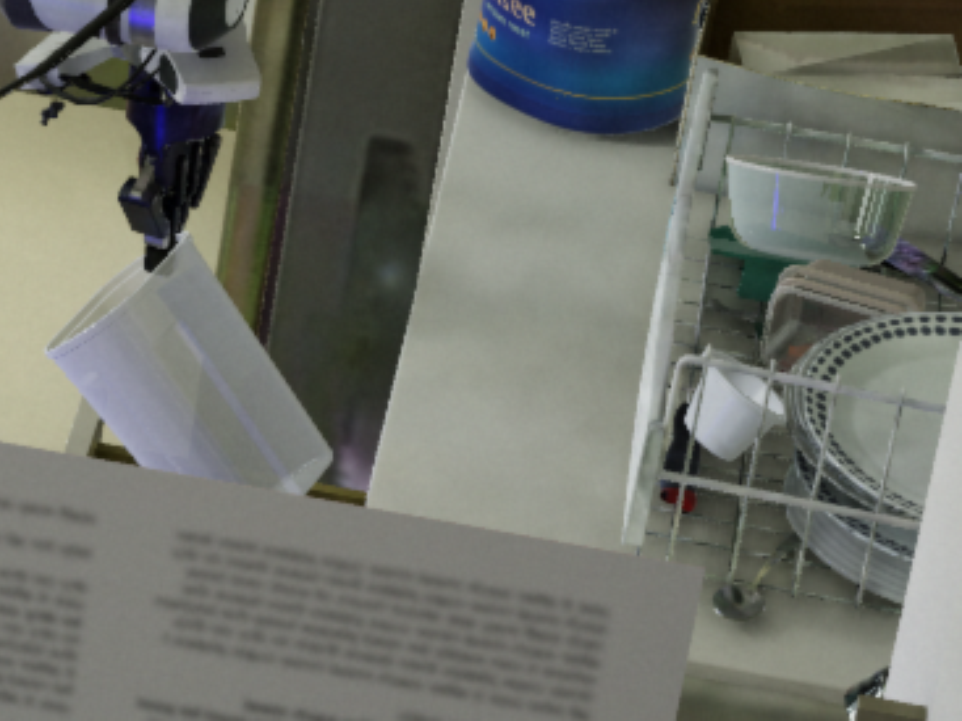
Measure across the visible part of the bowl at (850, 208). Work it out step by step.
True span ≈ 13.2 cm
Edge pixels: (729, 198), (901, 226)
Span in pixels = √((901 - 729)² + (226 - 198)²) = 174 px
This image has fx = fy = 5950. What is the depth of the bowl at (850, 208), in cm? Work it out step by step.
Distance = focal length × true span / span in pixels = 5950 × 13.2 / 174 = 451.4 cm
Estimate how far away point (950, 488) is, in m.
2.799
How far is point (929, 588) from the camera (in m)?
2.820
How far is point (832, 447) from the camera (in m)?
4.185
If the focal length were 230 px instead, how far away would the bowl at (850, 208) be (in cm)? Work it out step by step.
Distance = focal length × true span / span in pixels = 230 × 13.2 / 174 = 17.4 cm
